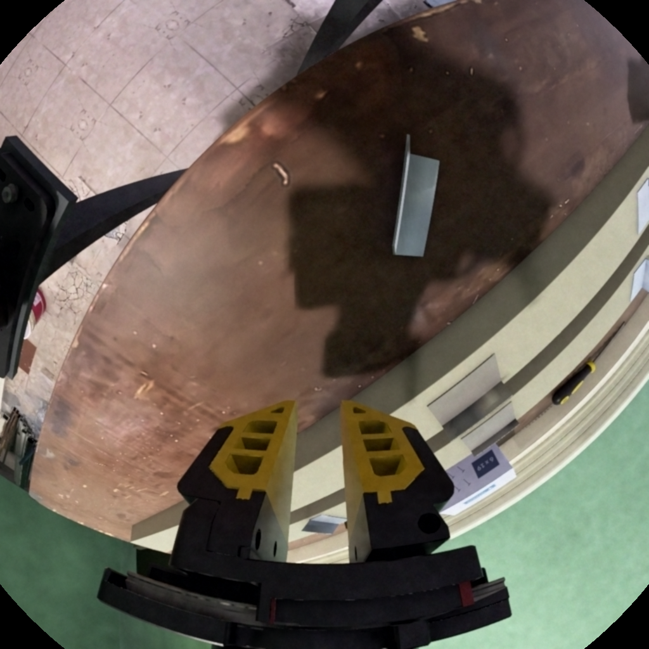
Report the depth value at the bracket seen at (411, 236).
16.9 centimetres.

What's the depth of the metal file seen at (558, 397) in this frame?
35.3 centimetres.

What is the distance between the camera and the cream profile seen at (502, 330)?
18.4 centimetres.

What's the range from the camera to point (611, 383)?
34.5 centimetres.

Estimate the camera's range to point (509, 305).
18.8 centimetres.

What is the direct line distance between point (514, 392) and the bracket seen at (411, 236)?
20.7 centimetres.

